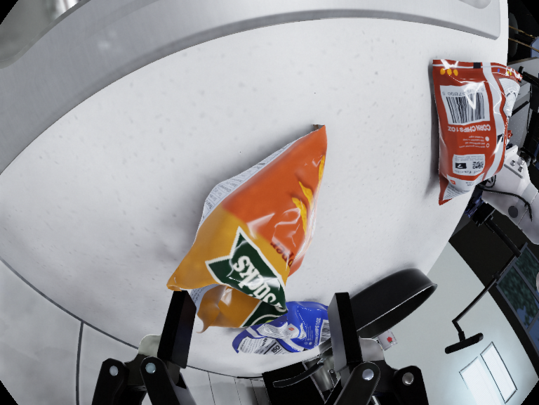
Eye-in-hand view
remaining end effector advance to the red snack bag near 468,144? (in inches) Tell me briefly.

2.9 inches.

Approach-axis distance from fingertips to the black frying pan near 377,306, please. (in inches) Tell me briefly.

The black frying pan near 377,306: 2.7 inches.

Tell me how far the end effector's fingertips are from the spot at pixel 345,31. (in inches) Tell me briefly.

About 5.9 inches.

The spot at pixel 123,306 — how far ahead of the fingertips along the approach axis? (in inches) Tell me briefly.

The spot at pixel 123,306: 0.7 inches.

how far left-right is the red snack bag near 468,144 relative to the hand
(in inches) Tell me briefly.

For the red snack bag near 468,144: 7.0 inches right.

